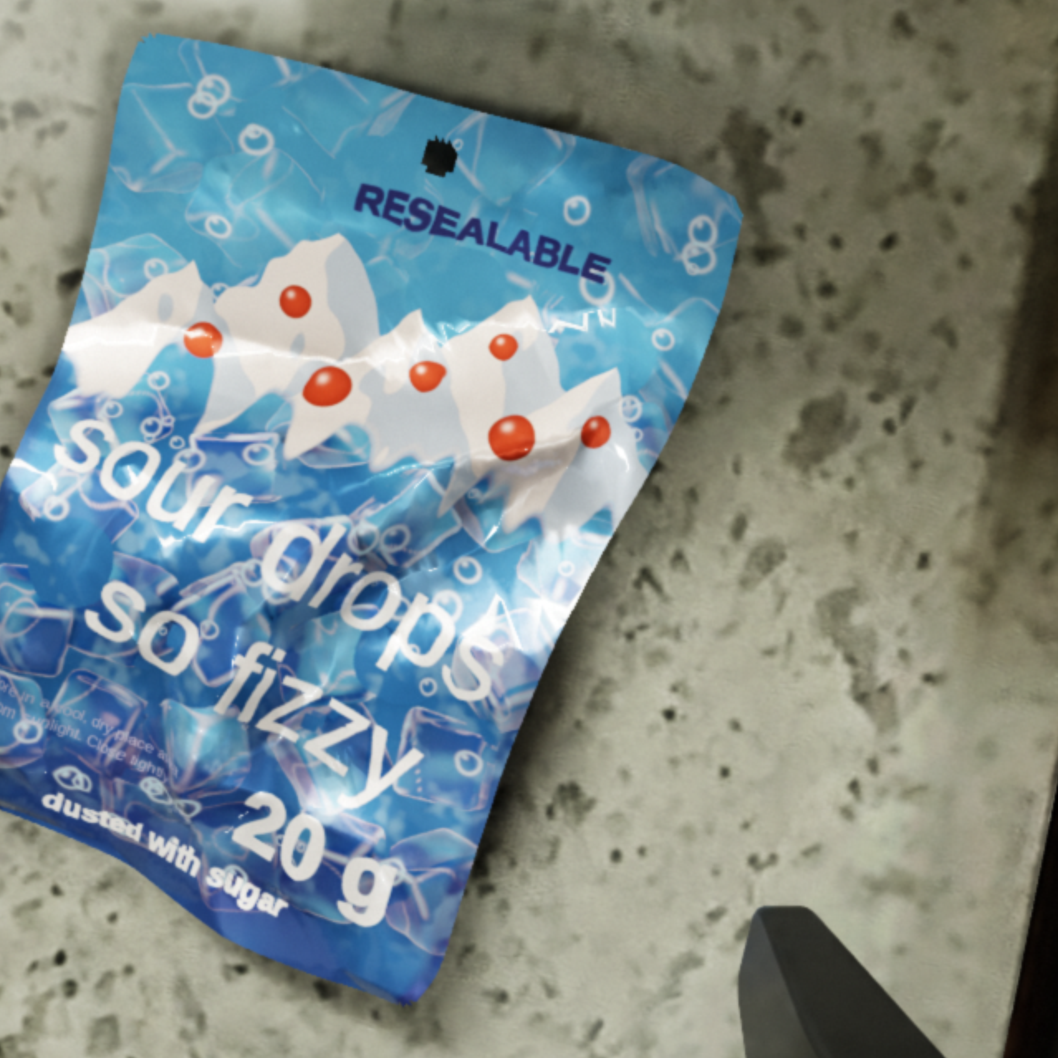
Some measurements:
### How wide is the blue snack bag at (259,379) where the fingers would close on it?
77 mm

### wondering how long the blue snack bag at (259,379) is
113 mm

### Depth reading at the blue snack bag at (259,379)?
227 mm

